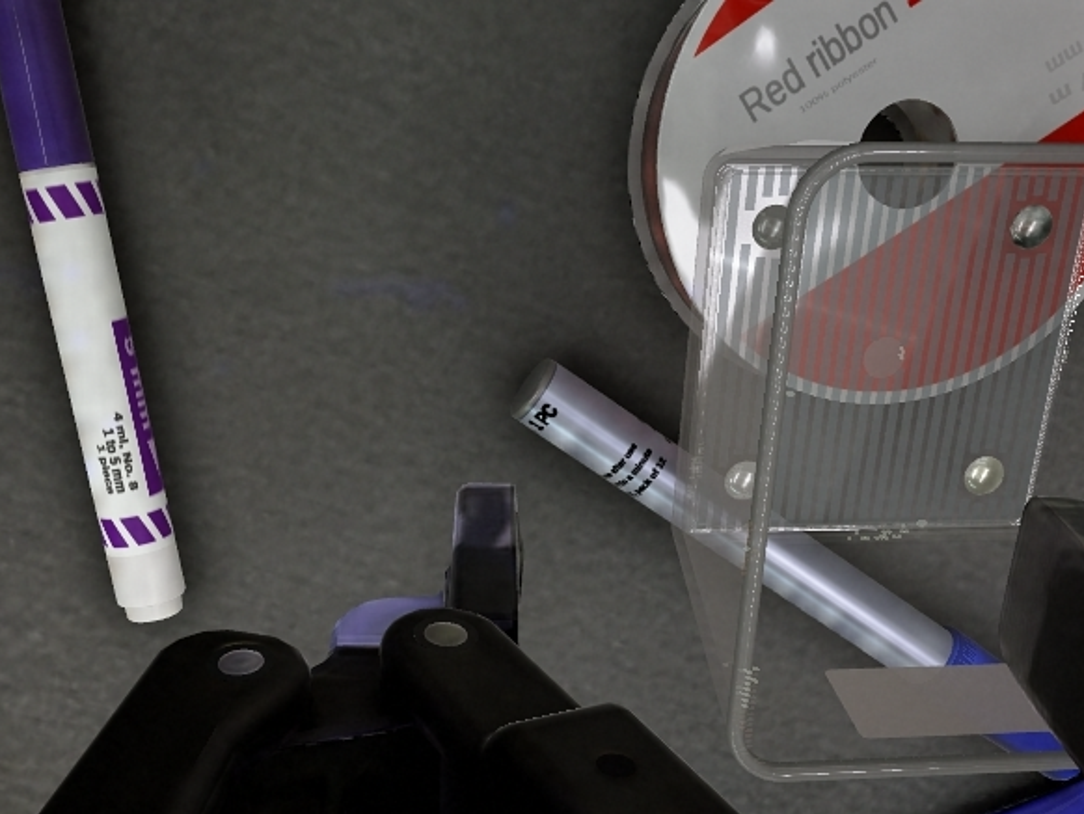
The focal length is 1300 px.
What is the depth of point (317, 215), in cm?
26.9
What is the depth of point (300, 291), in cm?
27.2
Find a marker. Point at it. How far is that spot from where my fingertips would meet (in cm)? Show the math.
Where the fingertips would meet: at (758, 545), depth: about 17.1 cm
Marker: at (630, 470), depth: about 27.4 cm
Ahead = object depth - fingertip depth = 27.4 - 17.1 = 10.3 cm
Right of the fingertips: about -0.3 cm
Down from the fingertips: about -1.5 cm
Straight-line distance = sqrt(ahead^2 + right^2 + down^2) = sqrt(10.3^2 + (-0.3)^2 + (-1.5)^2) = 10.4 cm
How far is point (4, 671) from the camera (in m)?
0.287
